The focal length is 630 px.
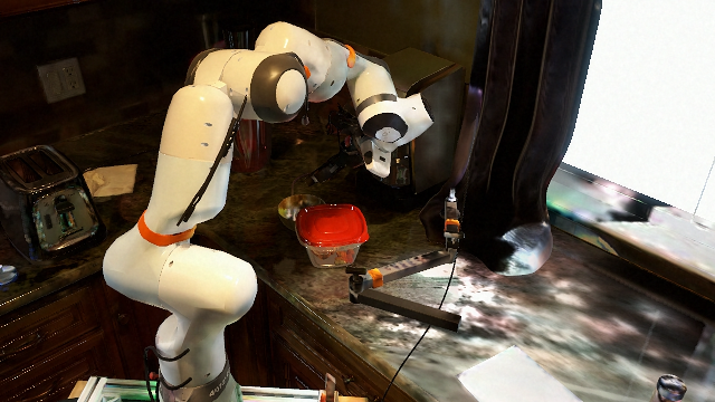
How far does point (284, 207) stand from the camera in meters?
1.584

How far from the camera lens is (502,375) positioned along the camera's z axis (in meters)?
1.185

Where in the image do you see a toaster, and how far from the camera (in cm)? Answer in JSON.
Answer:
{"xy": [63, 217], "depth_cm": 142.7}

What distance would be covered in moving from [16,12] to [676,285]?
61.62 inches

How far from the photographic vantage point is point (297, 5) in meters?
1.994

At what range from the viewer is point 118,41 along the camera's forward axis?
1942 millimetres

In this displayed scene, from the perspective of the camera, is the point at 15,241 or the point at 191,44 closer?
the point at 15,241

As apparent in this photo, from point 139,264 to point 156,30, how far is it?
127.3 centimetres

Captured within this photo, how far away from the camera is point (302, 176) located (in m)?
1.781

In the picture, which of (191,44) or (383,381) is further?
(191,44)

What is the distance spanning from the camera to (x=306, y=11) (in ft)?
6.483

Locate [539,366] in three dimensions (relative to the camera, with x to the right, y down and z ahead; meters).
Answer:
(0.347, 0.317, 1.205)

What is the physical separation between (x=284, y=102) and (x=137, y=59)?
1.242 m

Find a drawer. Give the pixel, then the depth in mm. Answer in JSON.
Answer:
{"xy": [25, 329], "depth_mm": 1419}

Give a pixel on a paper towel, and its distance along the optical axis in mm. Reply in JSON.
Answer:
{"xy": [115, 185], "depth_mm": 1726}

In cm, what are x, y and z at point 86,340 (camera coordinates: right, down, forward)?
(-66.3, 34.1, 154.4)

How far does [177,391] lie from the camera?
1054 millimetres

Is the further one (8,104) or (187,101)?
(8,104)

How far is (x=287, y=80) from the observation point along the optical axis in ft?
3.128

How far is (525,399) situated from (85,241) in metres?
1.028
